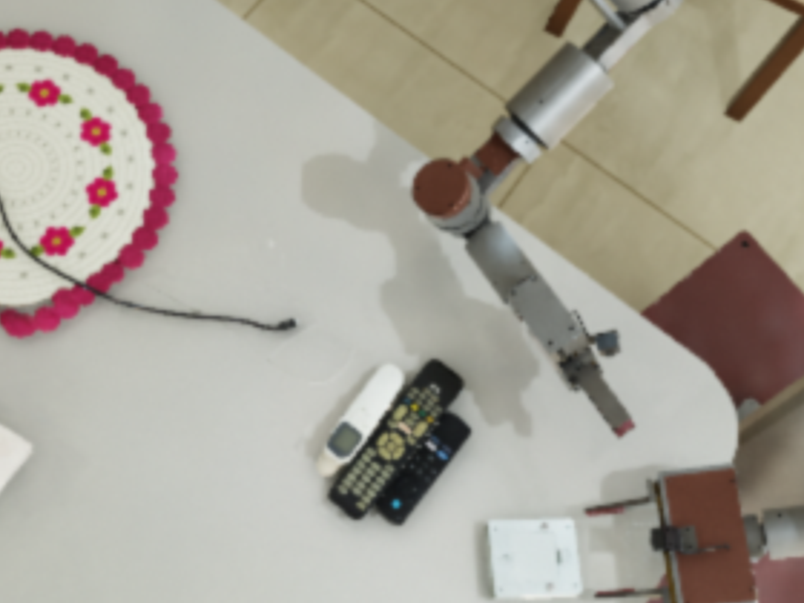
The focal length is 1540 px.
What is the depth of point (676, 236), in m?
2.809
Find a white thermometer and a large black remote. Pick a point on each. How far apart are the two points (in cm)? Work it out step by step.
White thermometer: pixel (343, 452), depth ≈ 170.4 cm
Large black remote: pixel (435, 389), depth ≈ 177.1 cm
Gap across the image ≈ 11.9 cm
Depth gap = 177.1 - 170.4 = 6.7 cm
Distance = √(gap across the image² + depth gap²) = √(11.9² + 6.7²) = 13.7 cm
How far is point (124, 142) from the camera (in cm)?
186.2
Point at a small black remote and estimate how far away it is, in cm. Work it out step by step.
Position in the image: (417, 480)
Opposite edges: (384, 519), (461, 419)
Size in the image = √((461 - 384)² + (519 - 419)²) = 126 px
Actual size ≈ 14.5 cm
Depth = focal length · actual size / size in the image = 1540 · 14.5 / 126 = 177.2 cm
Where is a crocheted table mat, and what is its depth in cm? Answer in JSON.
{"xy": [10, 116], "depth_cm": 185.2}
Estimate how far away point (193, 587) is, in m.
1.646
